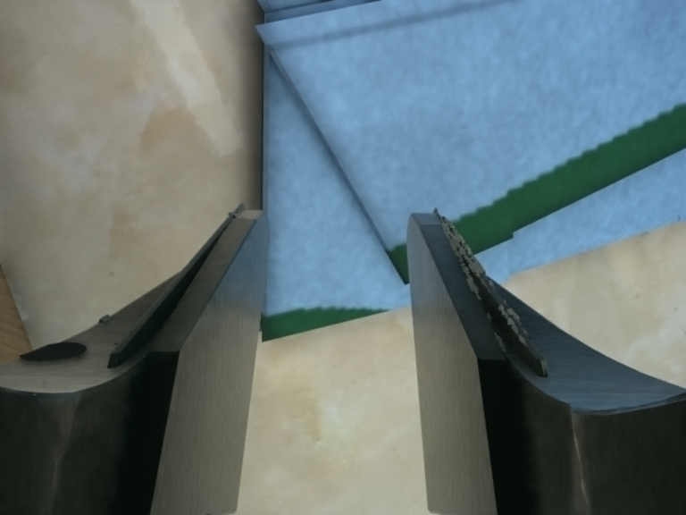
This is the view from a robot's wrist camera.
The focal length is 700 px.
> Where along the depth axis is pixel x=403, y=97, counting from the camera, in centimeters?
18
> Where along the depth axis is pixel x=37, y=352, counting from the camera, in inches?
3
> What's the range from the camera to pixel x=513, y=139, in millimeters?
195
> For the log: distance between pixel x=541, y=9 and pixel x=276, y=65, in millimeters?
70
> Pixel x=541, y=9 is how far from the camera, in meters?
0.18
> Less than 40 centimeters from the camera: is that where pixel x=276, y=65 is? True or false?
true
